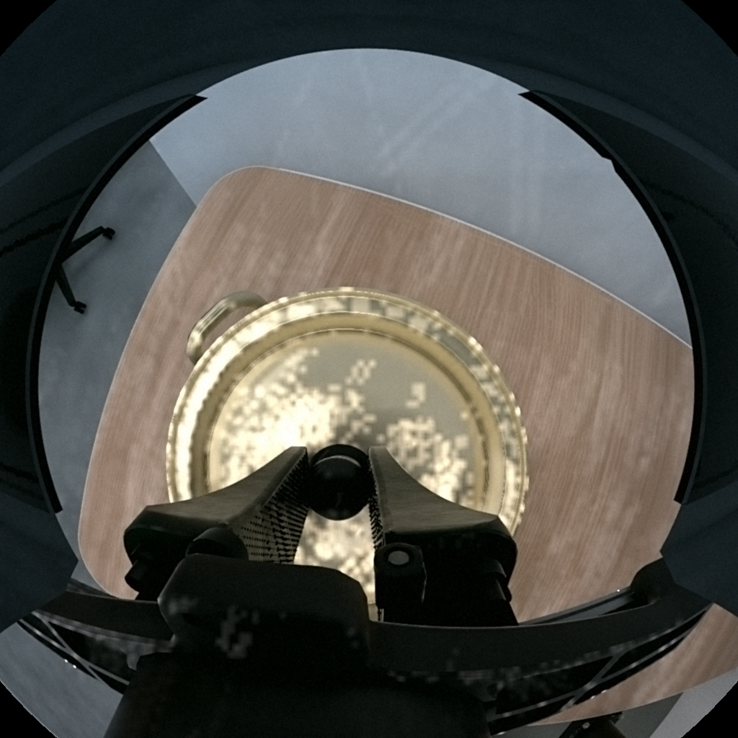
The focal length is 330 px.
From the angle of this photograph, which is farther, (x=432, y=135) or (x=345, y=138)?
(x=345, y=138)

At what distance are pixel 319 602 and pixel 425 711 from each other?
20mm

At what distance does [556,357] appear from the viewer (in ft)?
0.797

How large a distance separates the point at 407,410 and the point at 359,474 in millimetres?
39

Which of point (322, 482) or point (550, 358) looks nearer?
point (322, 482)

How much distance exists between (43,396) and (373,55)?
169.4cm

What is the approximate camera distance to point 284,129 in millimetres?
221

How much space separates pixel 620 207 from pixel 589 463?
0.658 ft

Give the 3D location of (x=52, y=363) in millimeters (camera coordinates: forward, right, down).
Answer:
(994, -1386, -24)

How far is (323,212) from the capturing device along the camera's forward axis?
0.868 ft

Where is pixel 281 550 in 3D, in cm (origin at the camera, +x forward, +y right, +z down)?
(7.8, -2.4, 4.9)

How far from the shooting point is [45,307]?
0.010 metres

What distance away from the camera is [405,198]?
0.266 m

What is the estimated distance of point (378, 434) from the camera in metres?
0.132

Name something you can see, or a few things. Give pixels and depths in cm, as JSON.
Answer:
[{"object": "gold pot", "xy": [205, 321], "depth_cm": 15.5}, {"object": "chair", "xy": [76, 243], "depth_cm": 97.2}]

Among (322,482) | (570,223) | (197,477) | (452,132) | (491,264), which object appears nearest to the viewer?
(322,482)

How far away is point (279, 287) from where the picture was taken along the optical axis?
9.93 inches

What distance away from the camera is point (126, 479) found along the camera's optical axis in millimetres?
224
